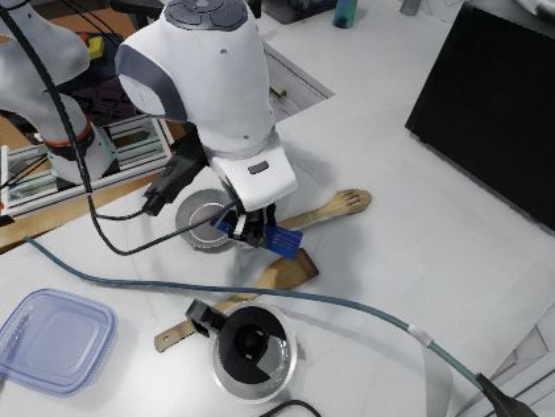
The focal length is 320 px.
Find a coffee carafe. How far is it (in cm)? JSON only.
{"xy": [262, 364], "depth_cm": 49.2}
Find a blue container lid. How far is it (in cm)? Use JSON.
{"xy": [29, 355], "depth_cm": 44.5}
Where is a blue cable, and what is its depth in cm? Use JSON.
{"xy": [440, 399], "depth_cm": 35.6}
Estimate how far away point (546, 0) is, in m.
0.504
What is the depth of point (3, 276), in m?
0.585
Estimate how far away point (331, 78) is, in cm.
97.5
